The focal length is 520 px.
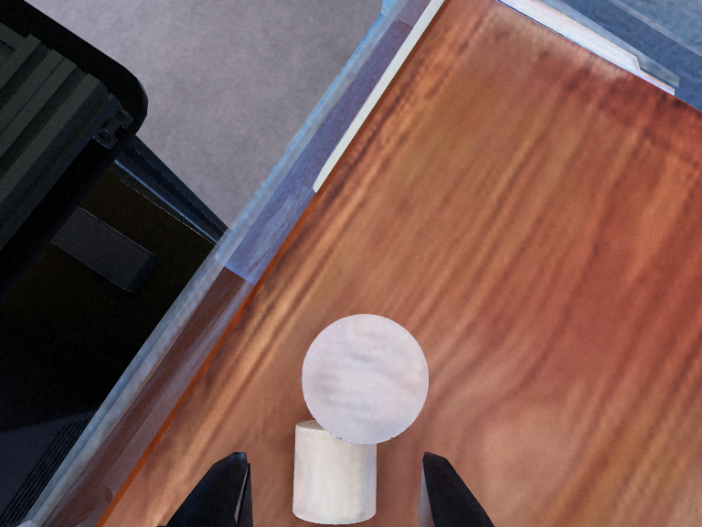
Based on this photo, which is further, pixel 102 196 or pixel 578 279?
pixel 102 196

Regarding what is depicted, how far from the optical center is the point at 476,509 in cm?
13.4

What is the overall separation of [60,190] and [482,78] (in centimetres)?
20.8

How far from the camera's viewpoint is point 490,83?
22.9 cm

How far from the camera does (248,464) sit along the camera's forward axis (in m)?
0.157

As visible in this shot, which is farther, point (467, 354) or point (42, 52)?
point (42, 52)

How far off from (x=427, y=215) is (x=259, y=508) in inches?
5.27

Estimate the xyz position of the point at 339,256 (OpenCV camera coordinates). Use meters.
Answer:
(-0.005, -0.003, 0.216)

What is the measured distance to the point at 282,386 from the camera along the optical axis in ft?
0.681

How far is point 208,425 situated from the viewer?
20.5cm

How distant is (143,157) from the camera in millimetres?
354

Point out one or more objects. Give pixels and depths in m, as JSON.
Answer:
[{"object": "tall cylinder", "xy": [363, 359], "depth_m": 0.122}]

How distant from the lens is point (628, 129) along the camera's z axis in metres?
0.225

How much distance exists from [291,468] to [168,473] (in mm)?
47

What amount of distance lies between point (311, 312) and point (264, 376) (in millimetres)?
31

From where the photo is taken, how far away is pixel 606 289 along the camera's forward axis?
214 millimetres

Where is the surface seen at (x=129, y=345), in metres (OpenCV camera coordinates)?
(-0.307, 0.113, 0.722)

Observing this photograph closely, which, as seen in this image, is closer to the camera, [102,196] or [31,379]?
[31,379]
